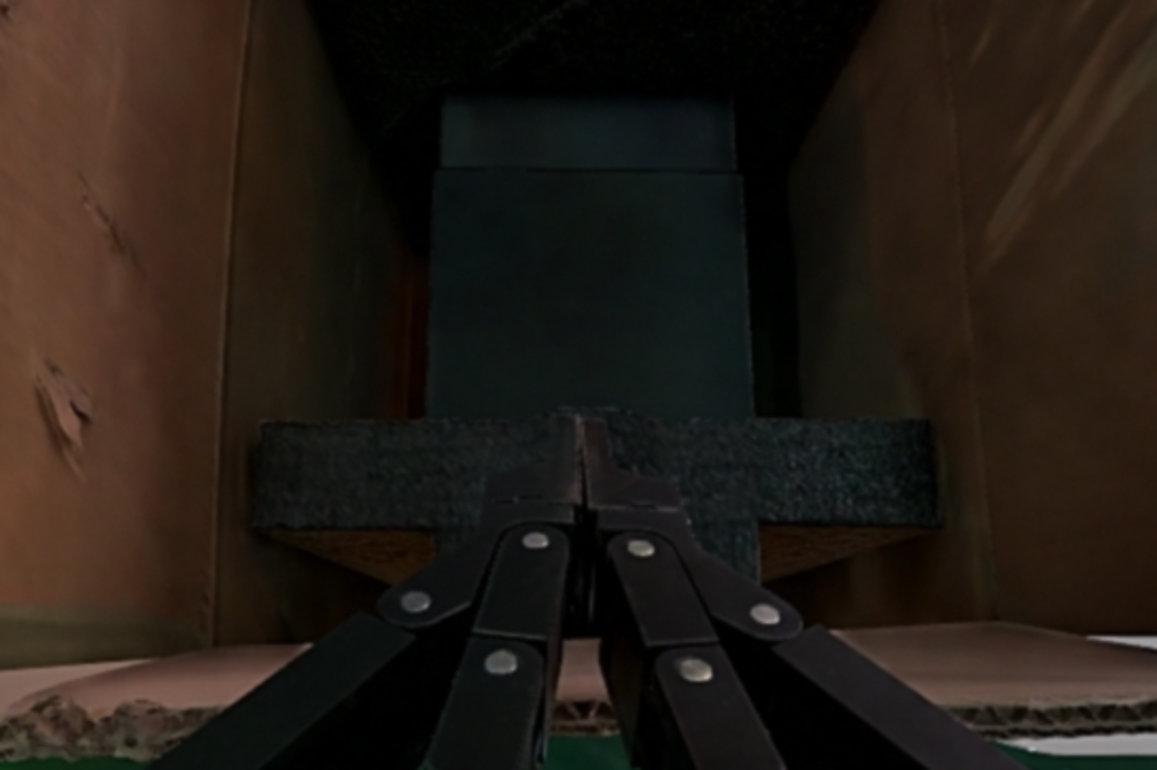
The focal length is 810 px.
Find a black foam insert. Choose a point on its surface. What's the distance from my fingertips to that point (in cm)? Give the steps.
Where the fingertips would meet: pixel (575, 456), depth ≈ 17.1 cm
Black foam insert: pixel (461, 3), depth ≈ 40.2 cm
Forward = object depth - fingertip depth = 40.2 - 17.1 = 23.1 cm
Right of the fingertips ≈ -5.4 cm
Down from the fingertips ≈ -22.7 cm
Total distance = √(forward² + right² + down²) = √(23.1² + (-5.4)² + (-22.7)²) = 32.8 cm
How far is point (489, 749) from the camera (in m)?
0.087
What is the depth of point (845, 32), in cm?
41.7
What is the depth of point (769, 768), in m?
0.087
